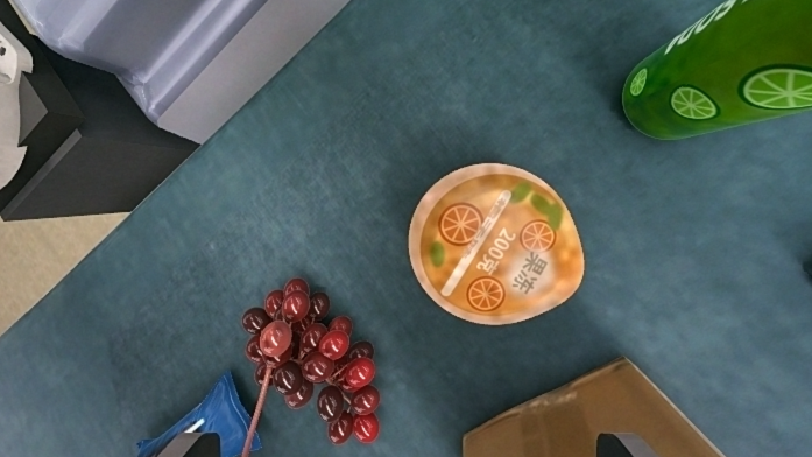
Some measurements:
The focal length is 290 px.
**How far forward until the jaws are level with the green drink can?**
Around 2.4 cm

**Nearest to the fingers out of the surface at <350, 354> and the surface at <189, 365>?**
The surface at <350, 354>

**Shift needed to aim at the green drink can, excluding any forward motion?**
12.1 cm right, 10.7 cm up

